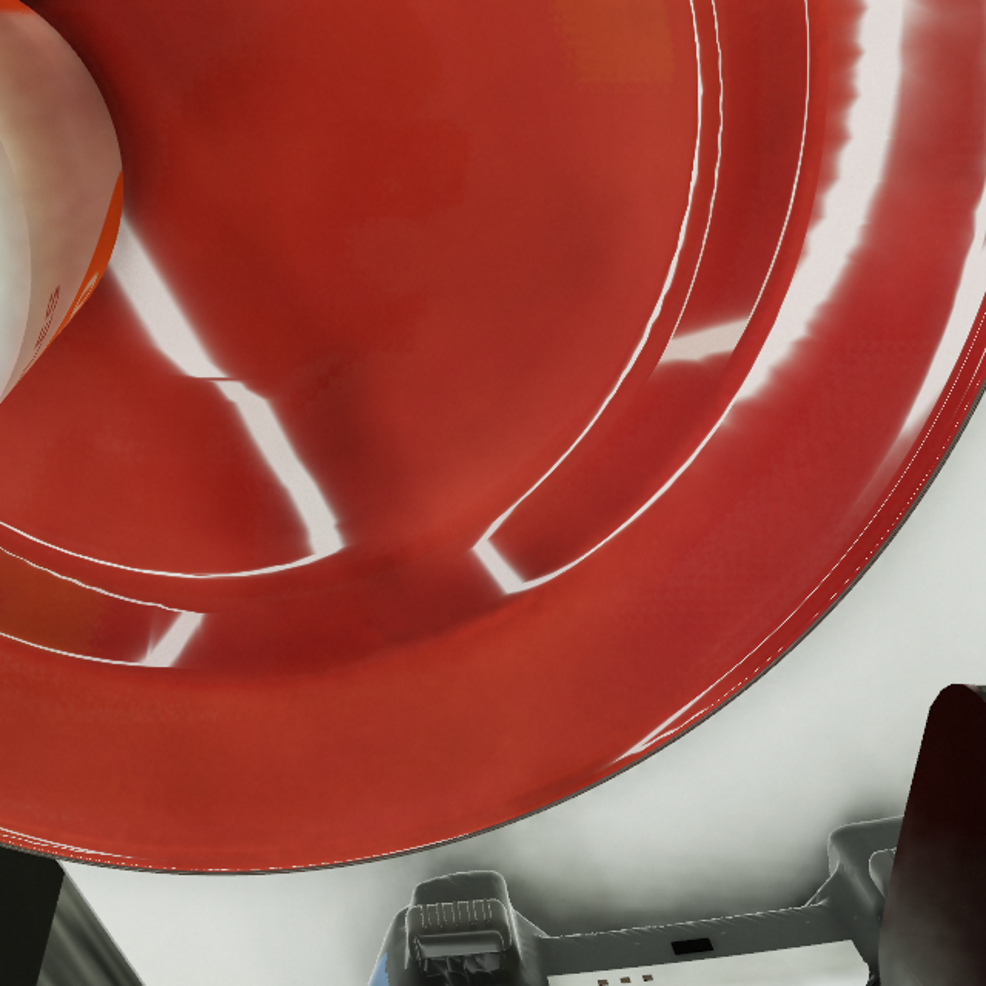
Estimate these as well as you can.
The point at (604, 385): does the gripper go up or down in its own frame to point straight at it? In the gripper frame, the vertical direction toward the point at (604, 385) is down.
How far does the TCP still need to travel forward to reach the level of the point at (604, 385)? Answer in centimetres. The forward distance from the fingertips along the gripper's axis to the point at (604, 385) is 14.4 cm.
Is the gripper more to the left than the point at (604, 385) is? yes
